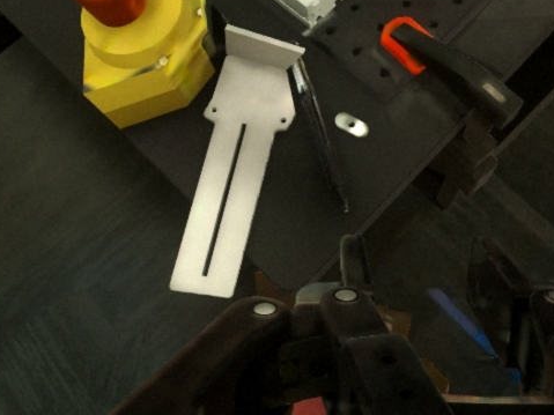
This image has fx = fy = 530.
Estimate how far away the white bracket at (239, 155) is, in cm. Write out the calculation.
Physical span ≈ 17.1 cm
Edge pixels: (204, 294), (269, 37)
Span in pixels = √((269 - 204)² + (294 - 37)²) = 265 px
Depth = focal length · physical span / span in pixels = 530 · 17.1 / 265 = 34.2 cm
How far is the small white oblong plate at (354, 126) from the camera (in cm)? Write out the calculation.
Physical span ≈ 2.4 cm
Edge pixels: (336, 116), (366, 133)
Span in pixels = √((366 - 336)² + (133 - 116)²) = 34 px
Depth = focal length · physical span / span in pixels = 530 · 2.4 / 34 = 37.4 cm
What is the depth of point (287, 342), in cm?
11.2
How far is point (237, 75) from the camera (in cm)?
37.5
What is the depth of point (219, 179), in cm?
35.1
